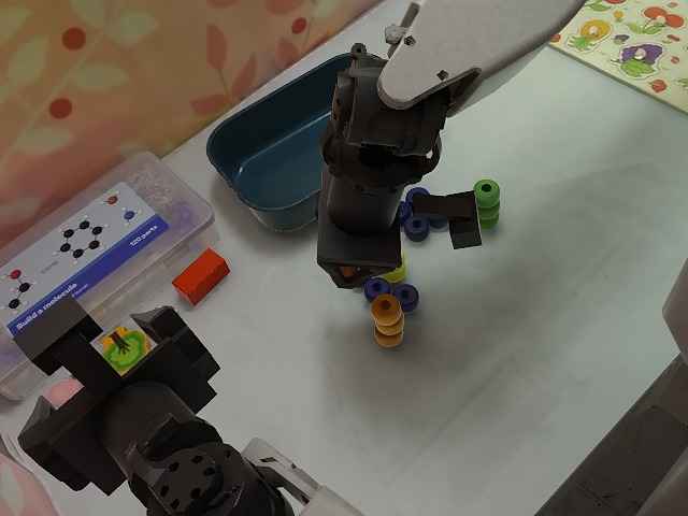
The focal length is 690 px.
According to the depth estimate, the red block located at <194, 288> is 29 inches from the camera.
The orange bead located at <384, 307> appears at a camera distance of 26 inches.
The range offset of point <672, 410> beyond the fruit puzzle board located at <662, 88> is 21 inches.
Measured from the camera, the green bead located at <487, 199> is 28 inches away.
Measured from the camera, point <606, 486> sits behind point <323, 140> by 23 inches.
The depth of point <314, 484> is 15 inches.
